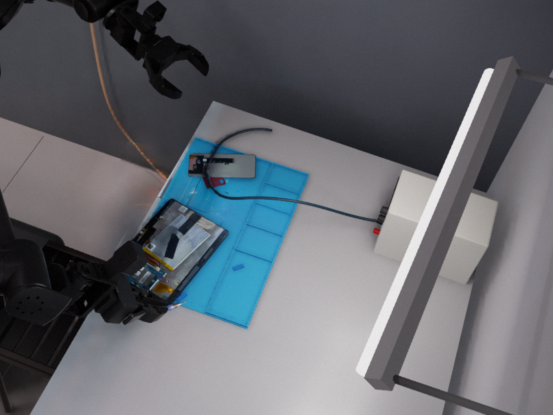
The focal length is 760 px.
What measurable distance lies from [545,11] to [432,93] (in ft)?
1.293

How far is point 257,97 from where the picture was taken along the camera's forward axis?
2.348 metres

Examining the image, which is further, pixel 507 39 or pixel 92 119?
pixel 92 119

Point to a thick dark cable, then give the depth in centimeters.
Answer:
(208, 165), 181.4 centimeters

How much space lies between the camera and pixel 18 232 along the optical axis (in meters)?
2.312

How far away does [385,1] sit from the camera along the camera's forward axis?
6.328 feet

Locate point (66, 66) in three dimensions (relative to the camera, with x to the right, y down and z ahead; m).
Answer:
(-0.707, -0.474, 2.539)

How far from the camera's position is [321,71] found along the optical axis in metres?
2.179

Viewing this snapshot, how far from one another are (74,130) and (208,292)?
4.592 feet

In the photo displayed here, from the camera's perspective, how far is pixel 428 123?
2.194 metres

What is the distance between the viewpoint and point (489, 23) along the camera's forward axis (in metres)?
1.877

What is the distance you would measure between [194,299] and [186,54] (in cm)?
58.7

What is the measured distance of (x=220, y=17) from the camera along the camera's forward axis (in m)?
2.152

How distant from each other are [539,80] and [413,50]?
0.763m

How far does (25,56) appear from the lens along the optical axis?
2.572m

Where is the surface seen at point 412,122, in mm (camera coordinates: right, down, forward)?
(396, -248, 2210)

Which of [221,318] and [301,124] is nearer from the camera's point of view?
[221,318]

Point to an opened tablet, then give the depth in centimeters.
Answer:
(172,289), 161.4 centimeters

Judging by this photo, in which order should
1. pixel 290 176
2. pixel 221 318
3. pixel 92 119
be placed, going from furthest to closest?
pixel 92 119, pixel 290 176, pixel 221 318
